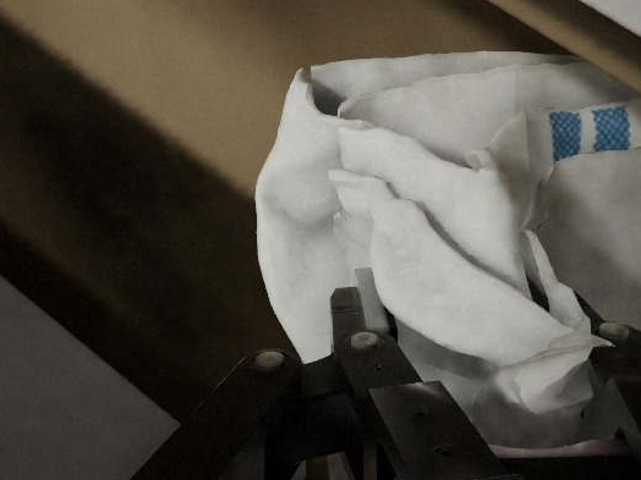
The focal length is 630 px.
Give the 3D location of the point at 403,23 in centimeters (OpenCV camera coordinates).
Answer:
(3.3, -8.6, 25.0)

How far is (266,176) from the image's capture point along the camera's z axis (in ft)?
0.542

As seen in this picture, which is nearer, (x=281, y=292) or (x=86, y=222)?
(x=281, y=292)

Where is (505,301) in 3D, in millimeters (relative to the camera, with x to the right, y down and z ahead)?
(36, 12, 124)

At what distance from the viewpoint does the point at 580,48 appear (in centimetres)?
11.2

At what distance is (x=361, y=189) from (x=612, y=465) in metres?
0.082

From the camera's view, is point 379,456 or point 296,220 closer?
point 379,456

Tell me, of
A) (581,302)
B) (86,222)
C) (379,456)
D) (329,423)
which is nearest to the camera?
(379,456)

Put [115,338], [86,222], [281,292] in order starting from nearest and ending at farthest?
[281,292] < [86,222] < [115,338]

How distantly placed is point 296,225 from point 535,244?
6.6cm

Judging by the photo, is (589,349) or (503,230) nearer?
(589,349)

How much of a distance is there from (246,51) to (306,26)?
0.107 feet

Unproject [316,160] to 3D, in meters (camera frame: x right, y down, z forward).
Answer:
(-0.001, -0.021, 0.164)

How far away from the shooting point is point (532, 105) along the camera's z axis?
180 millimetres

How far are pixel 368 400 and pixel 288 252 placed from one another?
3.03 inches

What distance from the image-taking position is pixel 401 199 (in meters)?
0.143

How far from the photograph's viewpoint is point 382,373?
112mm

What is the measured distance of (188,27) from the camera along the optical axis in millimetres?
291

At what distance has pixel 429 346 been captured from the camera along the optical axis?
0.523 feet

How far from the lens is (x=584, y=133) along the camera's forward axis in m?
0.178

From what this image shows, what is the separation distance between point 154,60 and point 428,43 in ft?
0.449

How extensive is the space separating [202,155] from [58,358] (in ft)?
0.620

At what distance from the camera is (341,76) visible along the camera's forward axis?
7.10 inches
